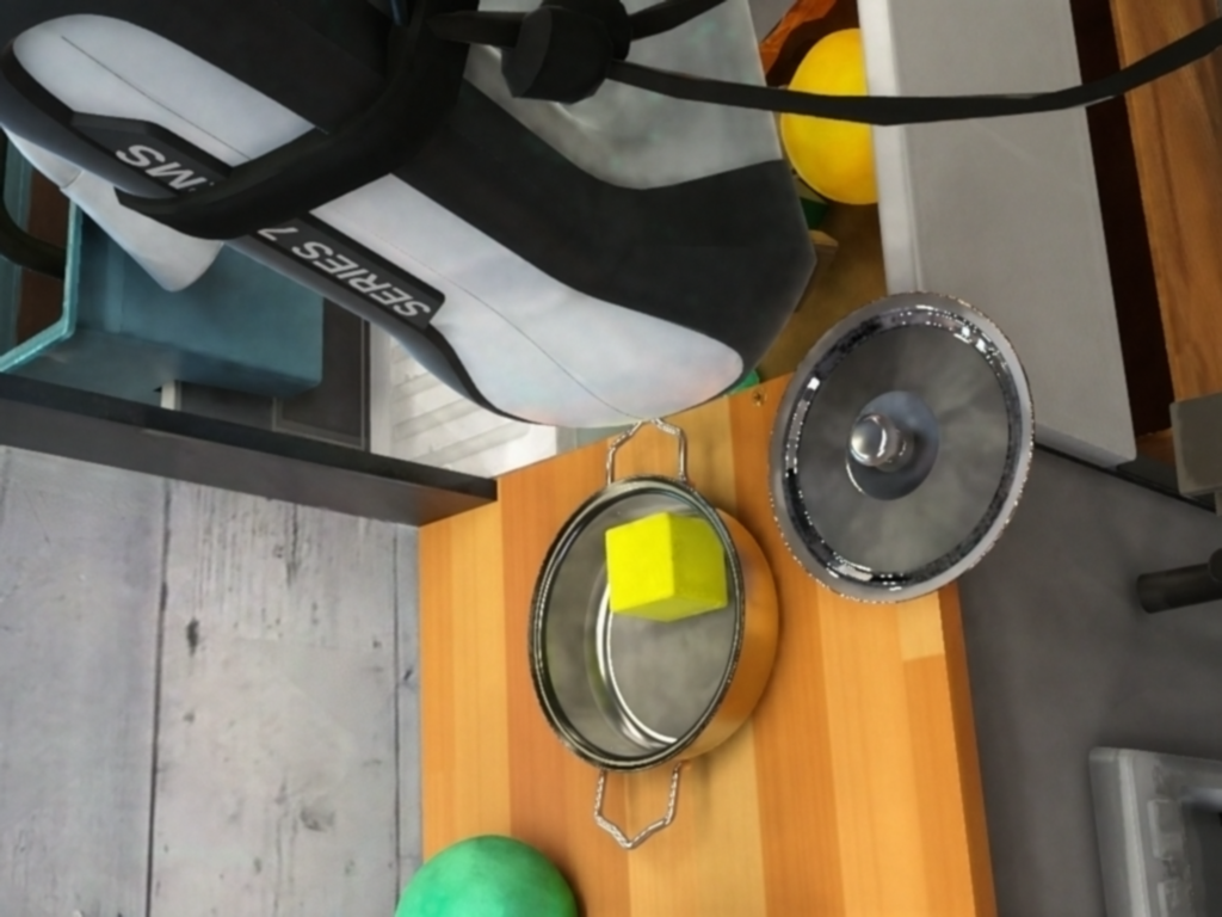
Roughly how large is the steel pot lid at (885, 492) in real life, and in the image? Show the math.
Physical size: about 10.1 cm
Edges: (850, 599), (951, 296)
Apparent size = sqrt((951 - 850)^2 + (599 - 296)^2) = 319 px
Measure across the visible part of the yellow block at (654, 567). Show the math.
Physical size: about 4.0 cm
Edges: (608, 571), (724, 562)
Apparent size = sqrt((724 - 608)^2 + (571 - 562)^2) = 116 px
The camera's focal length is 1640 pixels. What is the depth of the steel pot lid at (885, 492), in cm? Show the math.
Distance from the camera = focal length * physical size / apparent size = 1640 * 10.1 / 319 = 51.9 cm
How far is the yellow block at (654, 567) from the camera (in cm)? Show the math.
Distance from the camera = focal length * physical size / apparent size = 1640 * 4.0 / 116 = 56.6 cm
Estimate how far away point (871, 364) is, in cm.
53.5
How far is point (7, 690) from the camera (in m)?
0.545
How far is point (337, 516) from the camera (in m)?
0.660
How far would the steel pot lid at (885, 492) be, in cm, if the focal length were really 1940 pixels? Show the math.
Distance from the camera = focal length * physical size / apparent size = 1940 * 10.1 / 319 = 61.4 cm
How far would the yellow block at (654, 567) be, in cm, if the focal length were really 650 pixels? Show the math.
Distance from the camera = focal length * physical size / apparent size = 650 * 4.0 / 116 = 22.4 cm
